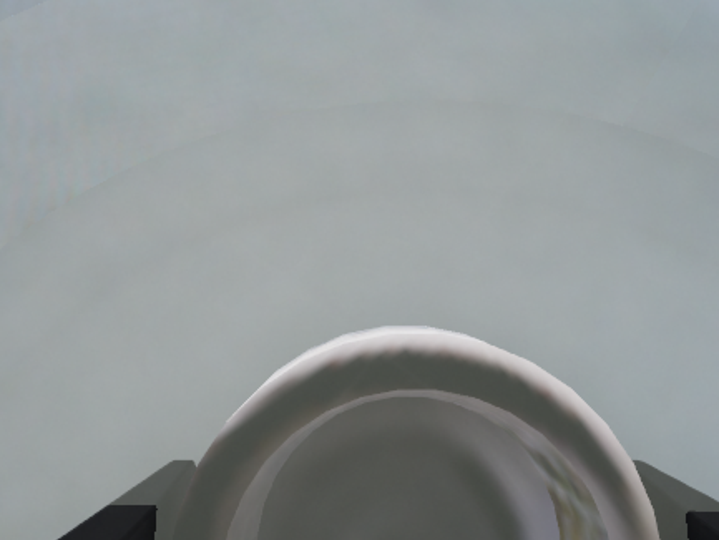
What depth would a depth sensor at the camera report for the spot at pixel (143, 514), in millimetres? About 74 millimetres.
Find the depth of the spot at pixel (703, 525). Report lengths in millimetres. About 72 millimetres.
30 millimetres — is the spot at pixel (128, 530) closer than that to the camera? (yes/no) No.
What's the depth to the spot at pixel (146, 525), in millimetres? About 73 millimetres.
